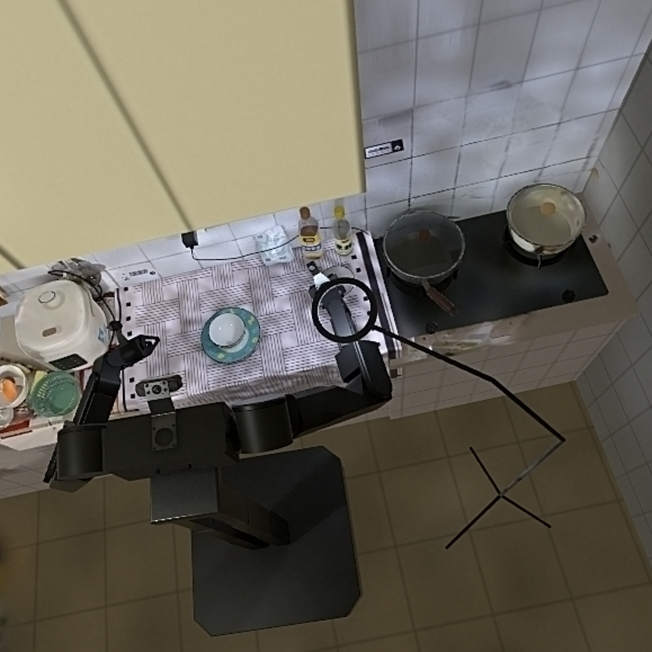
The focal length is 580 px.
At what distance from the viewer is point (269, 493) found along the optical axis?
2253mm

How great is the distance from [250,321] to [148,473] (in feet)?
2.40

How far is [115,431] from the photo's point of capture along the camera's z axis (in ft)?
4.06

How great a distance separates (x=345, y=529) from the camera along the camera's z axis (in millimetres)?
2172

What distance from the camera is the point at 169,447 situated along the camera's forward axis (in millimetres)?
1208

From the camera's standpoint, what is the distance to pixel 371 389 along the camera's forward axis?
1475 millimetres

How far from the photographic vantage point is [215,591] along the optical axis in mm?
2130

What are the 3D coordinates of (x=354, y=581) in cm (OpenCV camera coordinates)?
(10.0, 91.2, 209.8)

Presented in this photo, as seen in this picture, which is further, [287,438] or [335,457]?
[335,457]

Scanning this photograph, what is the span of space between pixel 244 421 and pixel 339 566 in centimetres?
114.5

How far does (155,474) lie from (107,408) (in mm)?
432

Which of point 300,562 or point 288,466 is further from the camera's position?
point 288,466

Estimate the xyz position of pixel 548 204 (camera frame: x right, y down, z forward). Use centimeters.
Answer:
(71.4, -38.9, 186.2)

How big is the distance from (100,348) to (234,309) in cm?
45.4

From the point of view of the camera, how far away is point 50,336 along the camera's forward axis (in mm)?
1748

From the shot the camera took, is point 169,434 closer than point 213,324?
Yes

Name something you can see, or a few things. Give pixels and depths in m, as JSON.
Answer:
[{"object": "glass wok lid", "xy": [412, 248], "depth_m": 1.850}, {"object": "cream rice cooker", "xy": [59, 310], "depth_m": 1.781}]

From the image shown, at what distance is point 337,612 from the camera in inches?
81.24
